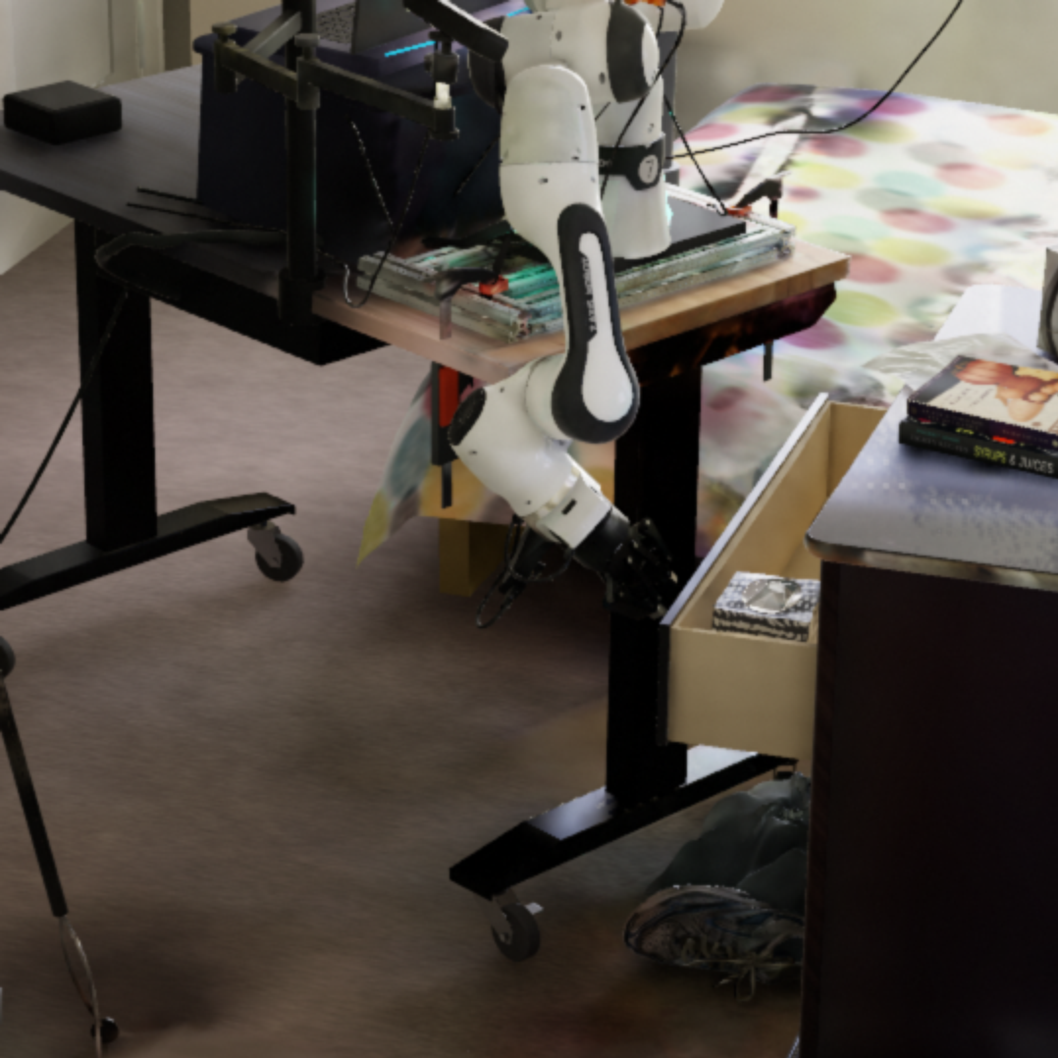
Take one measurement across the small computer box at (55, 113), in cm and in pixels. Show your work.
Physical size ≈ 16.1 cm
Edge pixels: (6, 125), (119, 99)
Apparent size = √((119 − 6)² + (125 − 99)²) = 116 px
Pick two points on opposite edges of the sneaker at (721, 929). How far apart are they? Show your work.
Physical size ≈ 10.9 cm
Edge pixels: (704, 968), (739, 889)
Apparent size = √((739 − 704)² + (968 − 889)²) = 86 px
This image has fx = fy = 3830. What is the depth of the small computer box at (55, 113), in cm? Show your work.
Distance from the camera = focal length × physical size ÷ apparent size = 3830 × 16.1 ÷ 116 = 531.6 cm
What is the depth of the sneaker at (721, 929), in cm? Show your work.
Distance from the camera = focal length × physical size ÷ apparent size = 3830 × 10.9 ÷ 86 = 485.4 cm
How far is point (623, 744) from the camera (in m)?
4.967
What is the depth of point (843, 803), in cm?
425.0
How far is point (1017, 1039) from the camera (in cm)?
430.6
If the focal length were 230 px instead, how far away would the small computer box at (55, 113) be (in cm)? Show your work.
Distance from the camera = focal length × physical size ÷ apparent size = 230 × 16.1 ÷ 116 = 31.9 cm
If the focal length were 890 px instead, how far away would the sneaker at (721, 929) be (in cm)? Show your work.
Distance from the camera = focal length × physical size ÷ apparent size = 890 × 10.9 ÷ 86 = 112.8 cm
